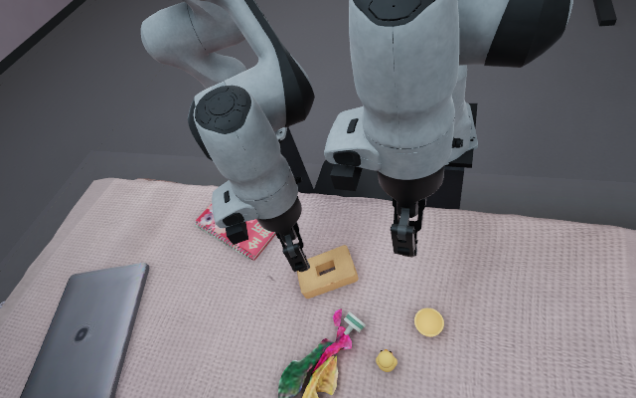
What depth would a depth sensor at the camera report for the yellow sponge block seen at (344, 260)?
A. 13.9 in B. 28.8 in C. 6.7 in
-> B
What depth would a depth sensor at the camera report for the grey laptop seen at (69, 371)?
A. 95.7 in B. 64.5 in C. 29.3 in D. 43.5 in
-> C
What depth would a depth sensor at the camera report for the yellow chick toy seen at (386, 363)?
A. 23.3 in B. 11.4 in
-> A
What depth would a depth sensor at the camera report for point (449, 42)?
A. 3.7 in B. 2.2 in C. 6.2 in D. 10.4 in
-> D
